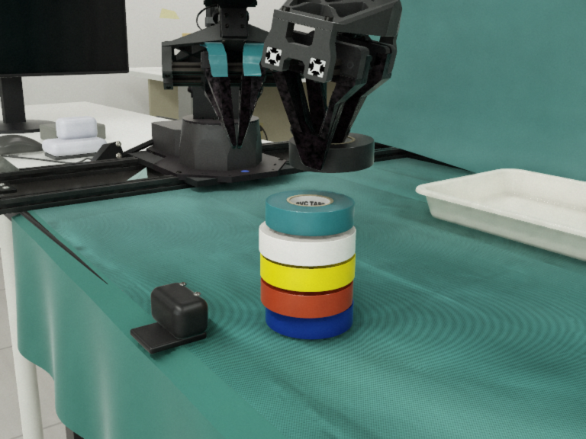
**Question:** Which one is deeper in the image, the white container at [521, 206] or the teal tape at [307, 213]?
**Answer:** That would be the white container.

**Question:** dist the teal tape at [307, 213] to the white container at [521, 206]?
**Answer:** roughly 522 mm

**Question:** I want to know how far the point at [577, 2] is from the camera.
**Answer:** 946 mm.

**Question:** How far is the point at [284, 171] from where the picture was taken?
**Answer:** 1029 mm from the camera.

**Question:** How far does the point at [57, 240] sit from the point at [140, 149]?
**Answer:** Roughly 442 mm.

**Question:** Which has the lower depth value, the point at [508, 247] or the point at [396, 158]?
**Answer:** The point at [508, 247] is nearer.

